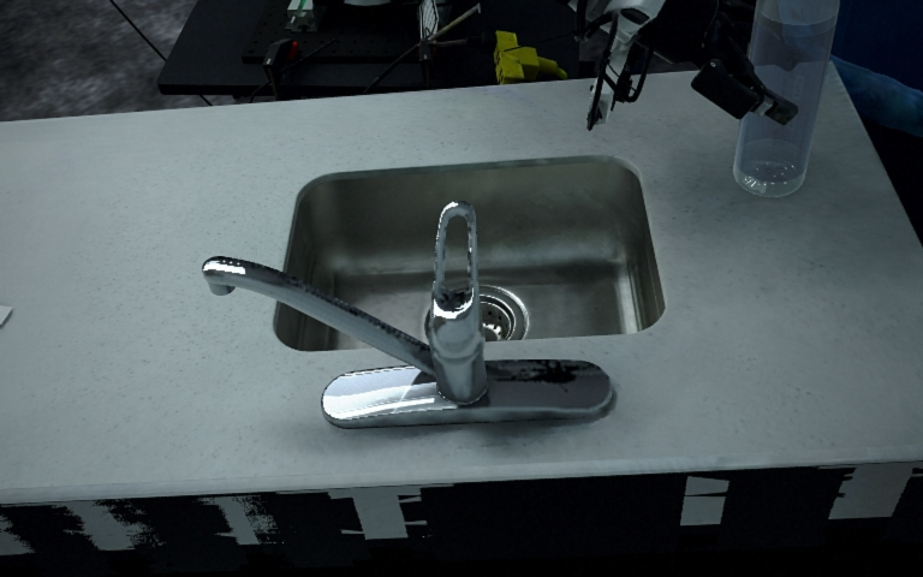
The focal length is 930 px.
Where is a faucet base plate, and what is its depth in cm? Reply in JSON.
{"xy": [369, 406], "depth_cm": 81.0}
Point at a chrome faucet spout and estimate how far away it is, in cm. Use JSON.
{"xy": [394, 339], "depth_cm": 78.2}
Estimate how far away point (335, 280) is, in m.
1.150
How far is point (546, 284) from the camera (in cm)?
112.2
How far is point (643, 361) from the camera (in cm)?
83.6
